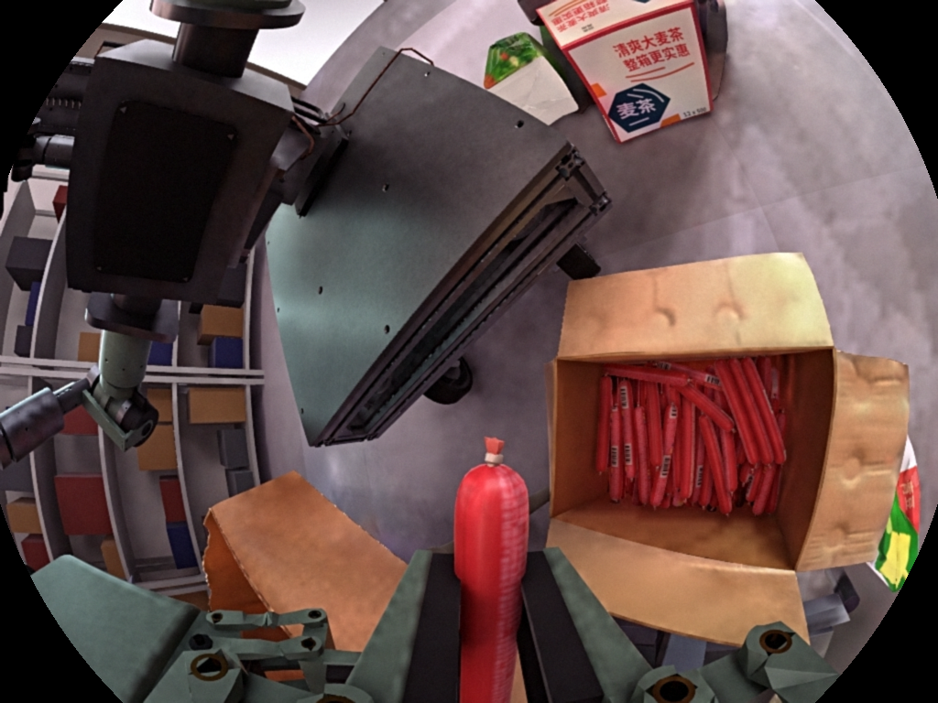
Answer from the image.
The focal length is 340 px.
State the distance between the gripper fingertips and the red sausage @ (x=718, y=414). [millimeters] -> 396 mm
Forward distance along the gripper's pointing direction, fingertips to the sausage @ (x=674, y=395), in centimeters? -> 31.2 cm
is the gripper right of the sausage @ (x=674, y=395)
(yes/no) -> no
